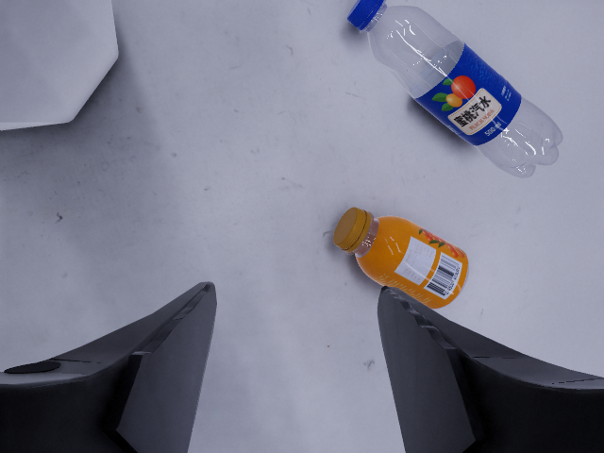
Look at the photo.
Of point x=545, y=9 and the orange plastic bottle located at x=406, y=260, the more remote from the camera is point x=545, y=9.
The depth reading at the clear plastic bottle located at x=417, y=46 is 32.5 cm.
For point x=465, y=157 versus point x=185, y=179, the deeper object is point x=465, y=157.
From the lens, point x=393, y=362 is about 12.8 cm away.
